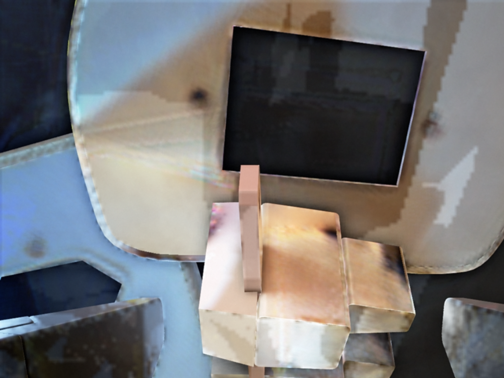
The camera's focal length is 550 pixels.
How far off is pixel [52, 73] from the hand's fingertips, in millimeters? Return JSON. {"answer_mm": 93}
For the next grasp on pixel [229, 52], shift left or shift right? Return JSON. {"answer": "left"}
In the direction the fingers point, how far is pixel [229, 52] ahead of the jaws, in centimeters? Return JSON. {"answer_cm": 2.8}
